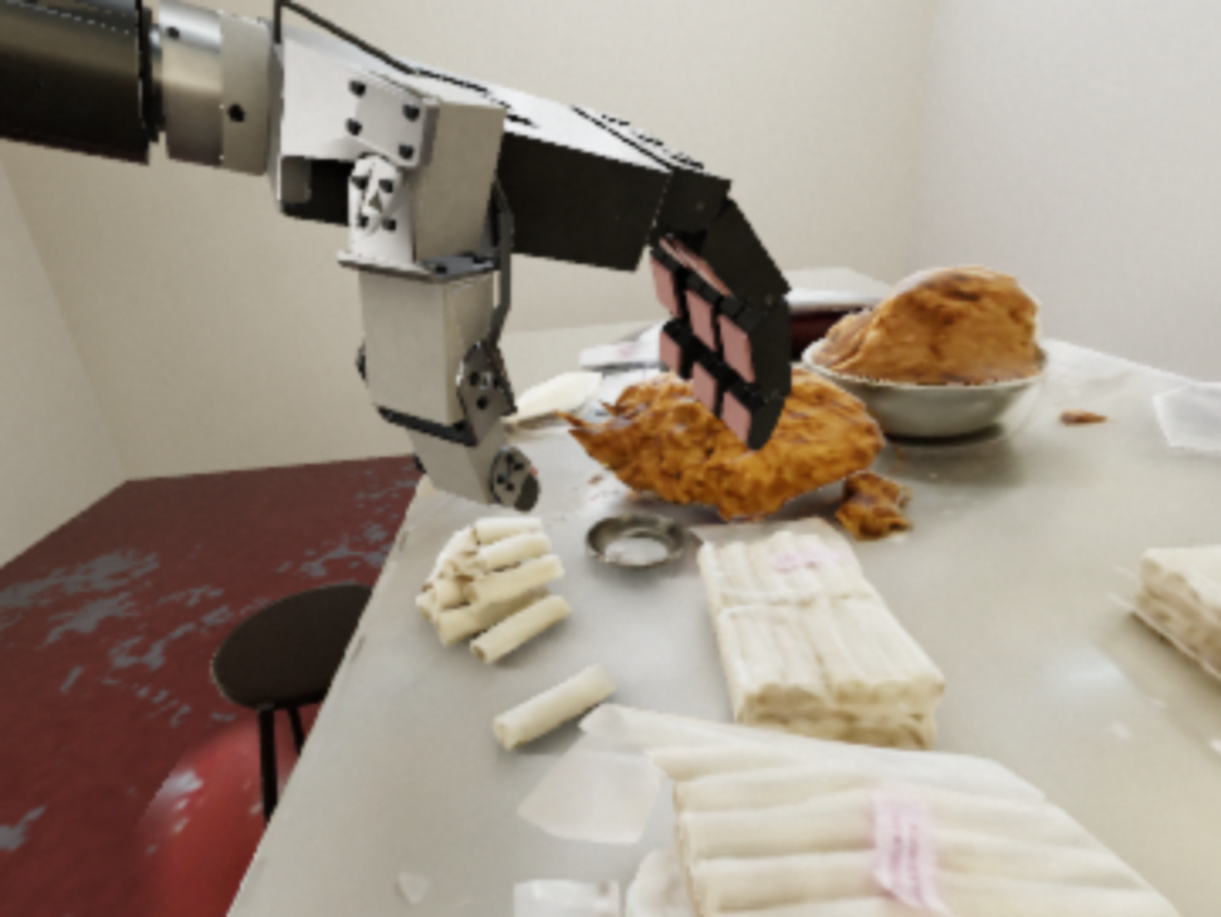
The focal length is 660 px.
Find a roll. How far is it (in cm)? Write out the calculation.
Position in the image: (509, 729)
Opposite edges: (497, 738), (611, 676)
Size in the image = sqrt((611 - 497)^2 + (738 - 676)^2) = 130 px
Actual size: about 7.6 cm
Distance from the camera = focal length * actual size / size in the image = 660 * 7.6 / 130 = 38.6 cm
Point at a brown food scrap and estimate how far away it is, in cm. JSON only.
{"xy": [864, 522], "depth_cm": 54.4}
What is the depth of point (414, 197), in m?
0.170
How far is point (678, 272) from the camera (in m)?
0.355
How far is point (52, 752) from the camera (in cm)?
158.9
